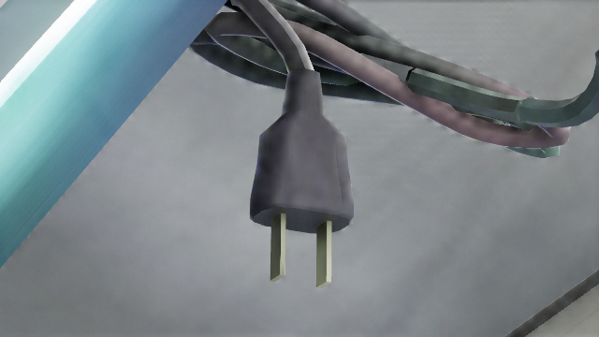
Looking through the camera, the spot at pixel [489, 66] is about 117.7cm away.
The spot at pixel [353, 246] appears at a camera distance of 110.2cm.
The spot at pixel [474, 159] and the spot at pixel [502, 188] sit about 2.7cm from each other.
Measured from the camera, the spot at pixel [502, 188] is 113.1cm away.
